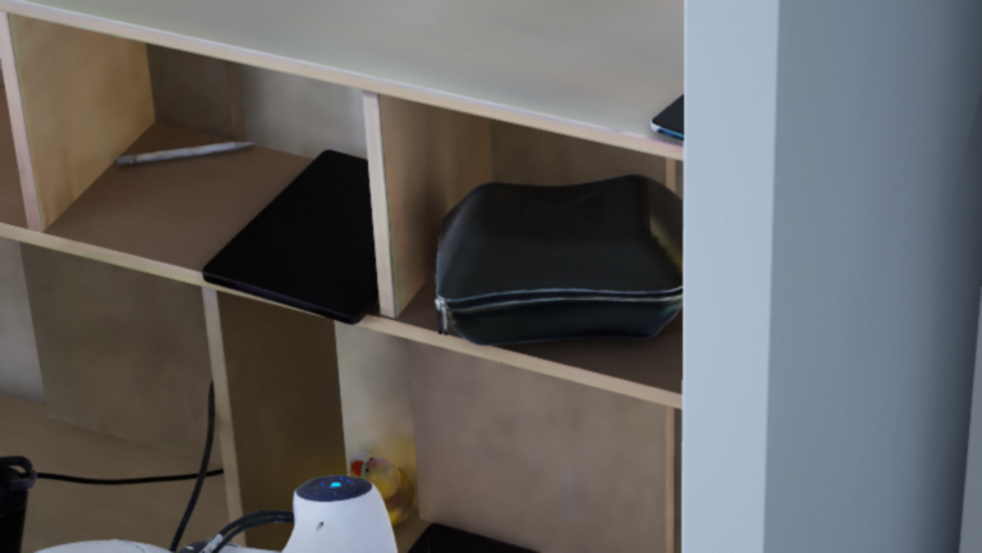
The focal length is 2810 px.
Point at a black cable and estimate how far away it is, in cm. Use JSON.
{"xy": [68, 478], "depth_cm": 290.4}
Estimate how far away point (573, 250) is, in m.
2.592
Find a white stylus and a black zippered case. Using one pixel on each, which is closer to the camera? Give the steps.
White stylus: pixel (168, 155), depth ~ 293.6 cm
Black zippered case: pixel (500, 279), depth ~ 258.9 cm
Depths: 258.9 < 293.6
Closer: black zippered case
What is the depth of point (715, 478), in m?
1.038
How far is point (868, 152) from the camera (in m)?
1.058
